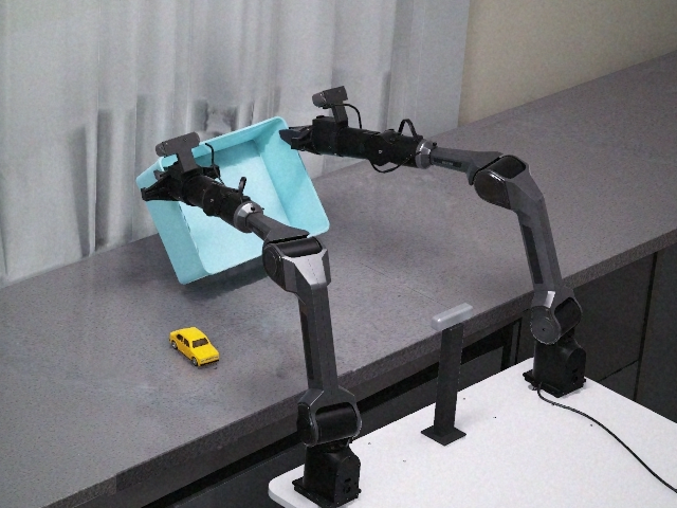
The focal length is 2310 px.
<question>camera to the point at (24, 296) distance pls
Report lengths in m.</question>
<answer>4.29 m</answer>
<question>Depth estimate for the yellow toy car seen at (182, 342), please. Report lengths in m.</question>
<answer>4.13 m</answer>
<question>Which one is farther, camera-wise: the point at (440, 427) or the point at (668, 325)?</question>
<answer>The point at (668, 325)</answer>
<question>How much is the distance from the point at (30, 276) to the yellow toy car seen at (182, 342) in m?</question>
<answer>0.41 m</answer>
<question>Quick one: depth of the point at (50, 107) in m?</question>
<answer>4.25 m</answer>
